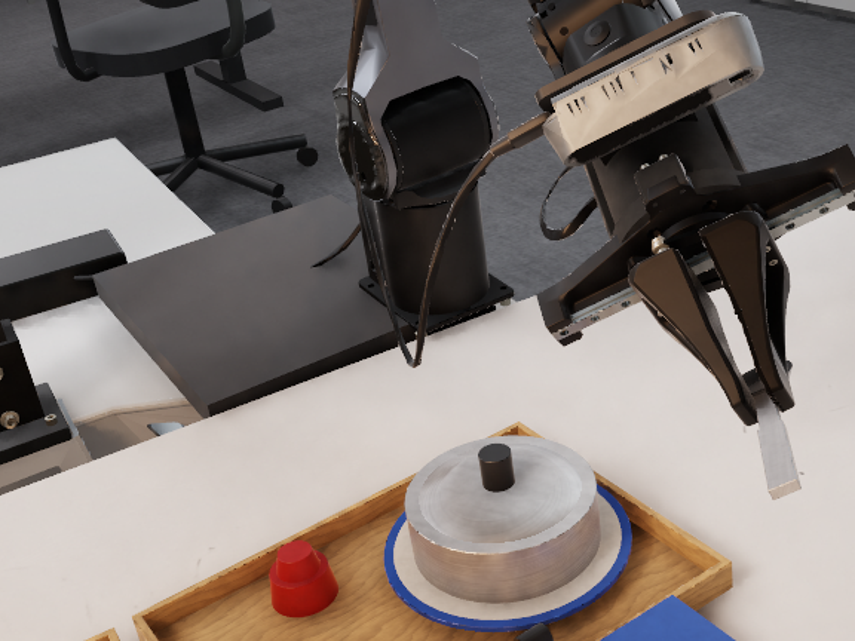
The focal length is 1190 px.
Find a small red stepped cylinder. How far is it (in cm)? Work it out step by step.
Location: (293, 576)
Endpoints: (300, 540), (306, 617)
Apparent size = sqrt((306 - 300)**2 + (617 - 540)**2) = 77 px
Actual size ~ 3.7 cm
Depth = focal length * actual size / apparent size = 1190 * 3.7 / 77 = 57.2 cm
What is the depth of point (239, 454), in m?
0.72
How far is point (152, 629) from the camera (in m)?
0.58
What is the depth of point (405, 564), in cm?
58.6
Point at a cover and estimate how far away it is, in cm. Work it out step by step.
Location: (462, 502)
Endpoints: (408, 530), (597, 509)
Apparent size = sqrt((597 - 408)**2 + (530 - 509)**2) = 190 px
Actual size ~ 9.0 cm
Depth = focal length * actual size / apparent size = 1190 * 9.0 / 190 = 56.4 cm
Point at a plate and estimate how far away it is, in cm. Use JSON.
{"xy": [606, 574], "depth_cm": 56.2}
